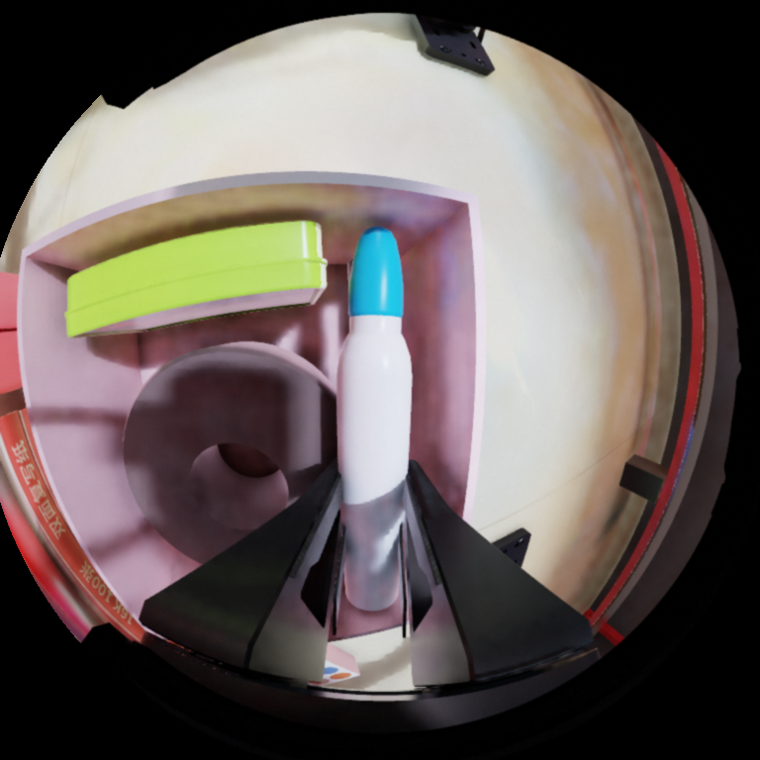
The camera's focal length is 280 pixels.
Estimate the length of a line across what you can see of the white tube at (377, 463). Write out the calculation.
Actual span ~ 2.1 cm
Edge pixels: (338, 463), (407, 463)
Apparent span = 407 - 338 = 69 px
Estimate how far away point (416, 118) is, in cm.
12.7
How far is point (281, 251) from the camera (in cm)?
6.4
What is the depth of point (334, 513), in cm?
7.0
